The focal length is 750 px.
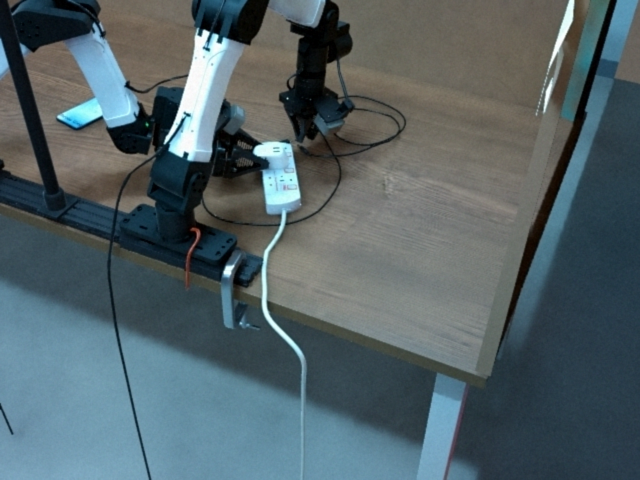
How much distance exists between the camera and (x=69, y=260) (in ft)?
7.96

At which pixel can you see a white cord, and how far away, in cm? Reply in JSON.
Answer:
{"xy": [266, 257], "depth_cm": 128.4}

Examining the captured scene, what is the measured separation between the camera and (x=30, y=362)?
82.78 inches

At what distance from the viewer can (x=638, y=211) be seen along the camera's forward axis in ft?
8.83

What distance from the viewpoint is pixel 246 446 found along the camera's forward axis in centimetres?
191.2

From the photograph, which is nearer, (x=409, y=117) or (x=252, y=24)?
(x=252, y=24)

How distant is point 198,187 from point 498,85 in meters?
0.82

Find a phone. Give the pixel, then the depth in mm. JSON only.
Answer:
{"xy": [85, 115], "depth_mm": 1611}

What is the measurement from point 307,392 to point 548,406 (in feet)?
2.14

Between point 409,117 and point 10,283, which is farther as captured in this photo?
point 10,283

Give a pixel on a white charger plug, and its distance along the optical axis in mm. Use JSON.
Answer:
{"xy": [279, 156], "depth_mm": 1424}

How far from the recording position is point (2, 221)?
2.57m

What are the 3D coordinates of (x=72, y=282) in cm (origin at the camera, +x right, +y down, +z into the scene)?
(-77.2, 13.3, 234.8)

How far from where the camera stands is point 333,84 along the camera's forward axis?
1757mm

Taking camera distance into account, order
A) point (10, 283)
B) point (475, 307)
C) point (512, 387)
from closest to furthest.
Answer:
point (475, 307), point (512, 387), point (10, 283)

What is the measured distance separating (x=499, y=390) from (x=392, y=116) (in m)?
0.87

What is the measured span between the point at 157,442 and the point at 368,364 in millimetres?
612

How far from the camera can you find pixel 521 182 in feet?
4.85

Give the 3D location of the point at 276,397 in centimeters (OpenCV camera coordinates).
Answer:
(-11.7, 42.5, 203.1)

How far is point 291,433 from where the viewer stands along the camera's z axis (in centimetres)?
194.5

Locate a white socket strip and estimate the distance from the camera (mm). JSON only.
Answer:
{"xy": [278, 199], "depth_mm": 1374}
